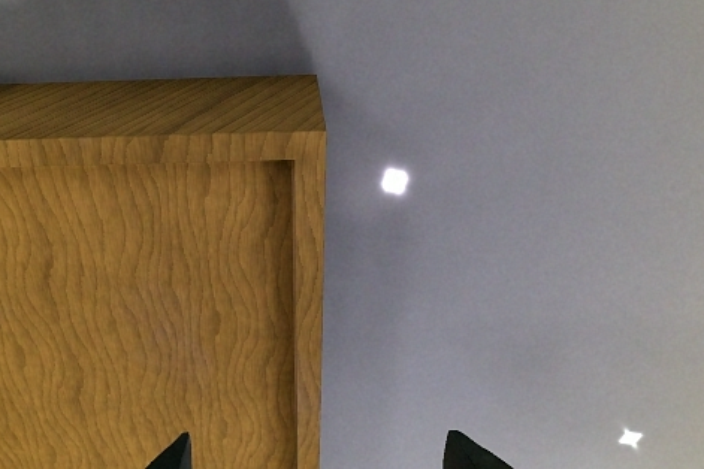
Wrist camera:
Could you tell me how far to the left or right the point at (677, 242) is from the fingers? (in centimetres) 14 right
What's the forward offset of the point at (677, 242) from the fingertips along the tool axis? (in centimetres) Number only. 11
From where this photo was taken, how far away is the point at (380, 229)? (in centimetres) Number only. 22
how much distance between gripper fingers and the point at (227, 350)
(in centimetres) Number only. 13
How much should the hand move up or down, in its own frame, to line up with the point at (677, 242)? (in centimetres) 1 down
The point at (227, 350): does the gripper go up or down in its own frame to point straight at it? down
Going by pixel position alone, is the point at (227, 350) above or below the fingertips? above
